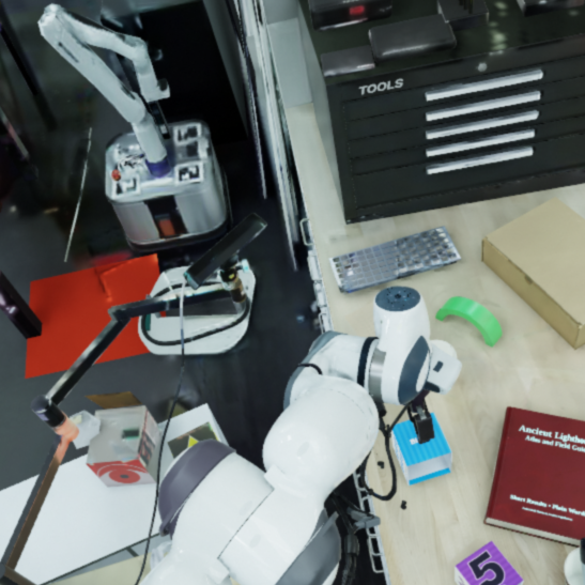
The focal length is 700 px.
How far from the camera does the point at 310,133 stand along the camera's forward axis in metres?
2.131

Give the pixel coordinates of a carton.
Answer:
[119, 441]

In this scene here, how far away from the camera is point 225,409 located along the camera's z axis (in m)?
2.597

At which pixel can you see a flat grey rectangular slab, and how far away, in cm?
(380, 271), 171.8 cm

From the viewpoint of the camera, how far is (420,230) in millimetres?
1808

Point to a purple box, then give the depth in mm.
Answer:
(493, 582), 1160 mm

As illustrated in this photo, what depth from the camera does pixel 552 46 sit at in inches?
60.04

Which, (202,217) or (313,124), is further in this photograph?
(202,217)

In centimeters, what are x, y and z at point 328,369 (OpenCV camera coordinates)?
(5.5, 11.7, 105.7)

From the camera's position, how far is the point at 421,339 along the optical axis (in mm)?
1072

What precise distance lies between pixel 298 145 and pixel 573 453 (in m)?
1.190

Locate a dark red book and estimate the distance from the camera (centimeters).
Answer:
[563,463], 131.6 centimeters

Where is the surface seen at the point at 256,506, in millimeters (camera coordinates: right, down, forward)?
(-38, 224, 722)

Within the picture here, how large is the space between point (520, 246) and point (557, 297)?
0.539ft

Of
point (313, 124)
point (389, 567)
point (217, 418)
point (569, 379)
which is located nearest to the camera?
point (389, 567)

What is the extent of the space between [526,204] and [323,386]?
1.157 m

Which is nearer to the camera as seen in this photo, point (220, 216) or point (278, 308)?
point (278, 308)

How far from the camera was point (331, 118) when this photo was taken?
1618 mm

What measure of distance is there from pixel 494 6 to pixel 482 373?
32.42 inches

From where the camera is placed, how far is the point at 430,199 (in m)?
1.820

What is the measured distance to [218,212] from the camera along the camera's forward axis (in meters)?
3.094
